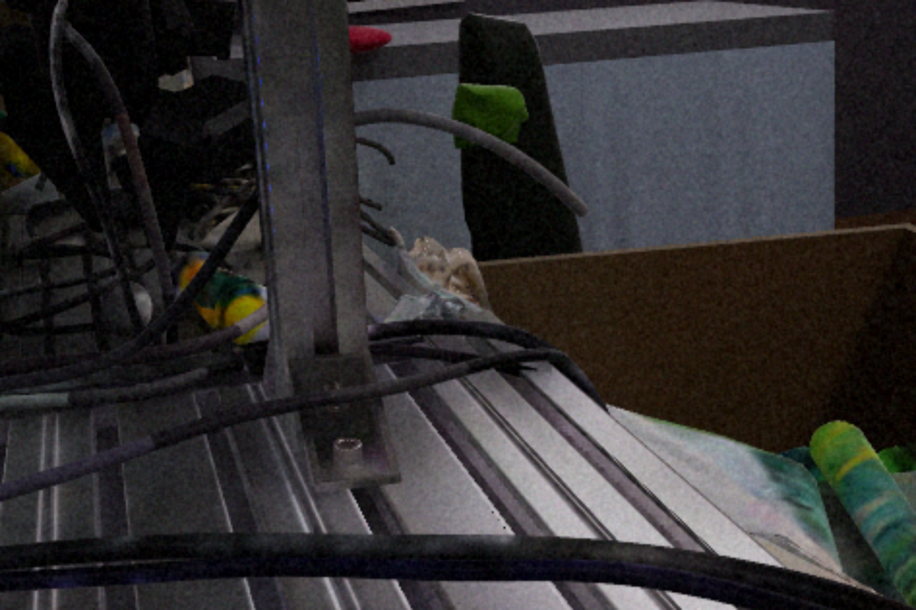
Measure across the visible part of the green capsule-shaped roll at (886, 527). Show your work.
Physical size: about 3.4 cm
Opposite edges: (866, 541), (913, 510)
Size in pixels = sqrt((913 - 866)^2 + (541 - 510)^2) = 56 px
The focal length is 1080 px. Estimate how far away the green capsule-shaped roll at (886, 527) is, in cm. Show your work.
Depth = focal length * physical size / size in pixels = 1080 * 3.4 / 56 = 65.6 cm
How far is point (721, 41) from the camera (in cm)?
225.9
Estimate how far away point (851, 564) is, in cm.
65.5
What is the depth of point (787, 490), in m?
0.632
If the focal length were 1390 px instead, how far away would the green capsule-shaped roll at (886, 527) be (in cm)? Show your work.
Depth = focal length * physical size / size in pixels = 1390 * 3.4 / 56 = 84.4 cm
